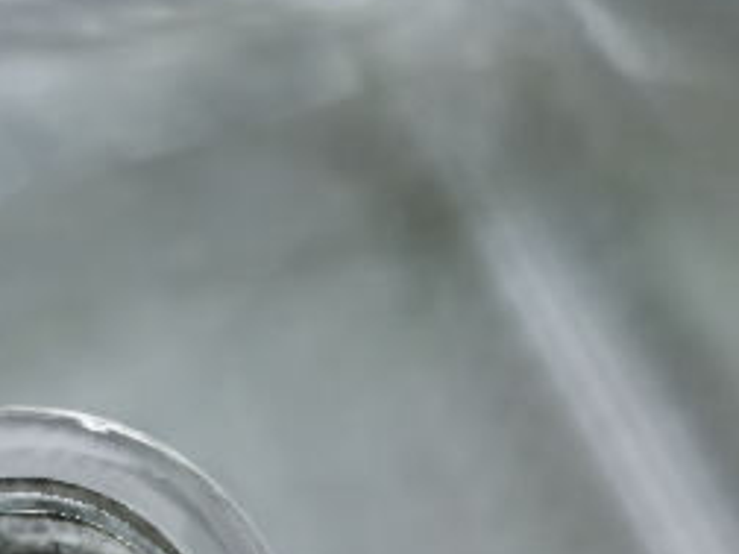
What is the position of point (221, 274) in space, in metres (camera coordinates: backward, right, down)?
(-0.345, -0.036, -0.001)

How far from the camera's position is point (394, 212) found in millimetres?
367

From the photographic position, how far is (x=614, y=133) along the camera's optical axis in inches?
13.96

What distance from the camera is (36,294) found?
12.95 inches

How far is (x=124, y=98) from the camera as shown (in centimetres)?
36.7

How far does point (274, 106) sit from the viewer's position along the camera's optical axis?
37.8 centimetres

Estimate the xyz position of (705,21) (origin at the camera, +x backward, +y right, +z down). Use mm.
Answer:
(-314, 72, -56)

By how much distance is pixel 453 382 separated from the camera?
34.3 centimetres

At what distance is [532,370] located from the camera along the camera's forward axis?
351 mm

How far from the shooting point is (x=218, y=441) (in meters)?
0.32

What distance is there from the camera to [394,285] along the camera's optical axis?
0.35 metres
